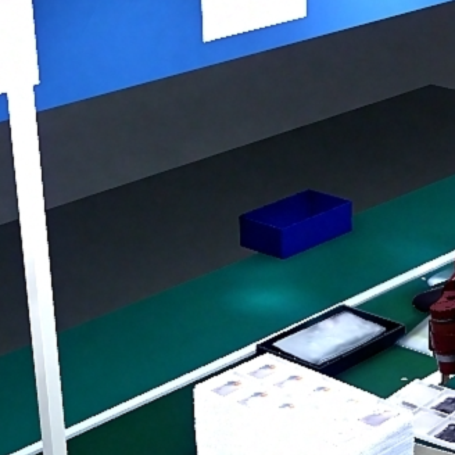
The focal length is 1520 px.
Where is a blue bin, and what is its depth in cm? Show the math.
Pixel: (311, 214)
Edges: (240, 245), (352, 202)
Apparent size = sqrt((352 - 240)^2 + (245 - 202)^2) = 120 px
Real size ≈ 35.0 cm
Distance = focal length * real size / apparent size = 1520 * 35.0 / 120 = 443.3 cm
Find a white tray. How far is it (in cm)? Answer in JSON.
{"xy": [437, 421], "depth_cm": 334.3}
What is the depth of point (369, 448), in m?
2.935
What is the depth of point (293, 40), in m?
3.173
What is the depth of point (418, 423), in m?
3.331
